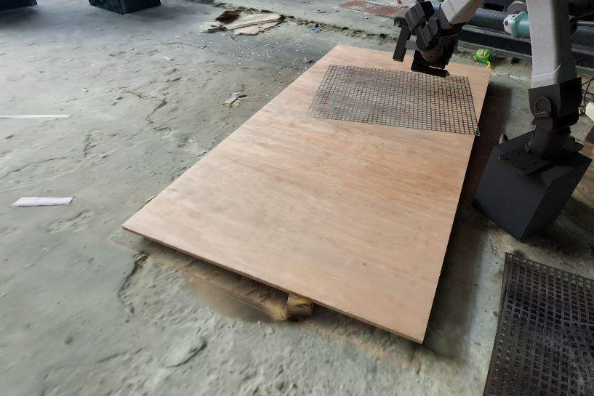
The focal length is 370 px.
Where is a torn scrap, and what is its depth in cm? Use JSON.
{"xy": [233, 19], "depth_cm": 193.7}
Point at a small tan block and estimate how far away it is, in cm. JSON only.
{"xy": [301, 308], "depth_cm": 66.2}
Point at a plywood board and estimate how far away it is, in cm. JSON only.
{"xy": [297, 203], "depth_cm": 84.1}
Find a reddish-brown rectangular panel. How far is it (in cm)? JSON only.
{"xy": [380, 9], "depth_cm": 211.1}
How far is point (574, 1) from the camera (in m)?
1.124
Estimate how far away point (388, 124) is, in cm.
111.0
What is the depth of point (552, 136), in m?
0.724
